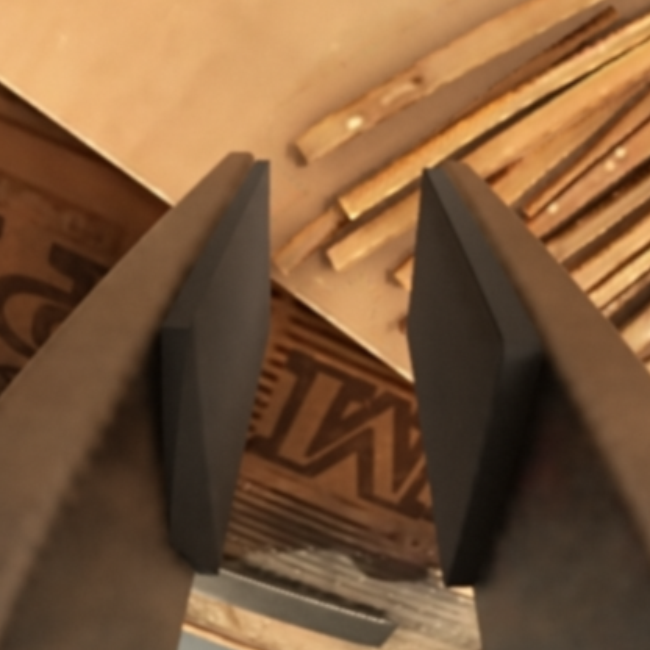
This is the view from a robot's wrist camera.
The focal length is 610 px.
Now determine: the spot at pixel (122,52) or the spot at pixel (60,247), which is farther from the camera?
Options: the spot at pixel (122,52) | the spot at pixel (60,247)
the spot at pixel (60,247)
Which one is closer up, the spot at pixel (614,77) or the spot at pixel (122,574)?
Options: the spot at pixel (614,77) | the spot at pixel (122,574)
the spot at pixel (122,574)
how far apart the spot at pixel (614,77) and the spot at pixel (585,264)
Options: 1.9 inches | 0.6 inches | 0.3 inches | 1.1 inches
1.9 inches
Out of the spot at pixel (517,310) and the spot at pixel (521,41), which one is the farther away?
Options: the spot at pixel (521,41) | the spot at pixel (517,310)
the spot at pixel (521,41)
What is the depth value of the spot at pixel (585,264)?
Options: 2.1 inches | 3.4 inches | 5.7 inches | 9.3 inches
5.7 inches
Please give distance of the spot at pixel (517,310) from the spot at pixel (122,52).
Options: 11.5 inches | 5.3 inches
5.3 inches
what is distance between the spot at pixel (521,41) and the spot at pixel (122,574)
Options: 3.1 inches | 5.3 inches | 9.3 inches | 1.8 inches
5.3 inches
